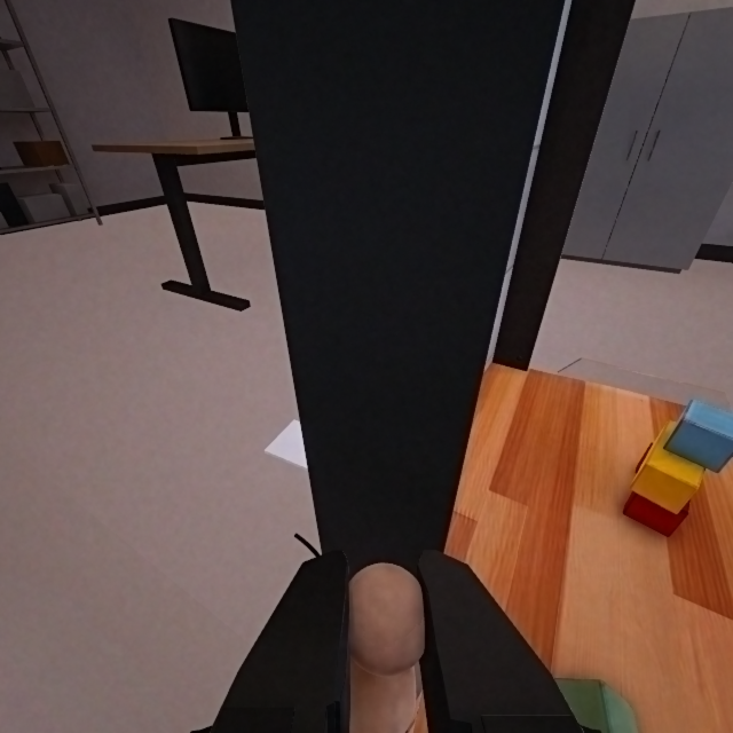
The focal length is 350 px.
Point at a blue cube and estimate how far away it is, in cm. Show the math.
Pixel: (700, 434)
Opposite edges: (692, 462), (717, 407)
Size in pixels = √((717 − 692)² + (462 − 407)²) = 60 px
Real size ≈ 4.0 cm
Distance = focal length × real size ÷ size in pixels = 350 × 4.0 ÷ 60 = 23.3 cm
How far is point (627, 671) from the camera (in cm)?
19.2
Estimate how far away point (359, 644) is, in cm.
6.9
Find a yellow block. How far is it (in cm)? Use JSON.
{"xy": [663, 477], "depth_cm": 23.0}
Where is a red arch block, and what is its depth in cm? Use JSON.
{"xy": [633, 504], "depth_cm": 25.8}
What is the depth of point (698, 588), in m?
0.225
